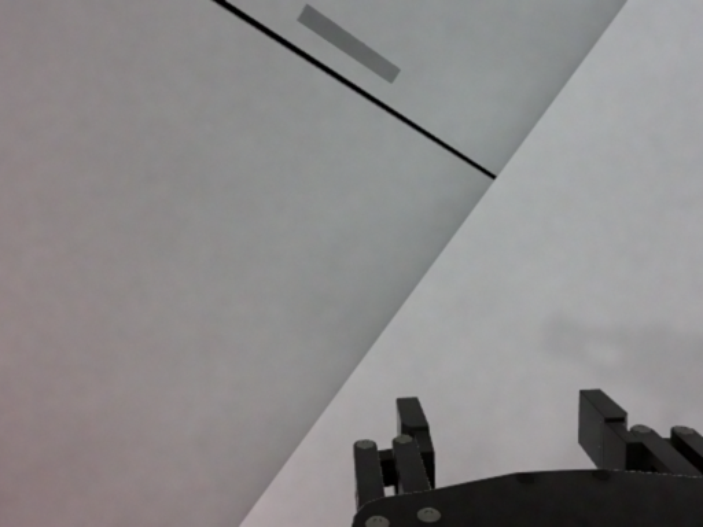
(1) Please report the left/right offset of the point at (602, 3) from the gripper. Round it. Tell me briefly.
Solution: It's 0.09 m right.
(2) Where does the point at (438, 0) sit relative to the end effector, in its frame, along all three axes? Round it. Tell me briefly.
Solution: To get to the point at (438, 0): 0.00 m left, 0.15 m up and 0.13 m forward.
(3) For pointing straight at the point at (482, 229), is the needed shift up or down in the camera frame? Tell me briefly.
Solution: Up in the wrist-cam view.
(4) Determine the axial distance between the fingertips and the point at (602, 3). Round it. Tell me briefly.
Solution: Around 0.17 m forward.
(5) How far forward of the tool tip is the point at (482, 229), along the tool axis? Round it. Tell me briefly.
Solution: Around 0.19 m to go.
